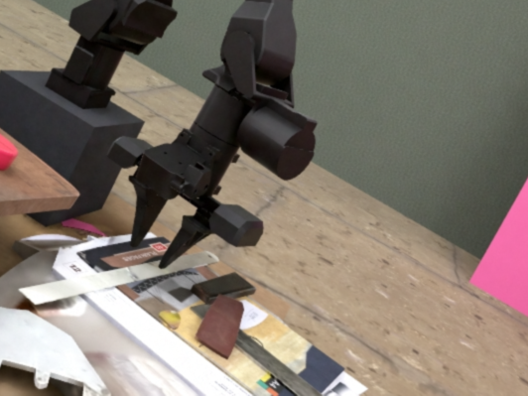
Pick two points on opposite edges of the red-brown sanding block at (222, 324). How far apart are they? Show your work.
True span ≈ 3.9 cm
Edges: (204, 315), (238, 332)
Span in the image = √((238 - 204)² + (332 - 315)²) = 38 px
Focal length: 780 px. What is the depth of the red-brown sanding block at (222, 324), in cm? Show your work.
Depth = focal length · true span / span in the image = 780 · 3.9 / 38 = 80.1 cm
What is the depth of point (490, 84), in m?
2.081
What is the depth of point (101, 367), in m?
0.680
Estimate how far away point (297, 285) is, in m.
1.240
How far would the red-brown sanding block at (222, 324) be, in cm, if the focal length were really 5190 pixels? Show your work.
Depth = focal length · true span / span in the image = 5190 · 3.9 / 38 = 532.7 cm
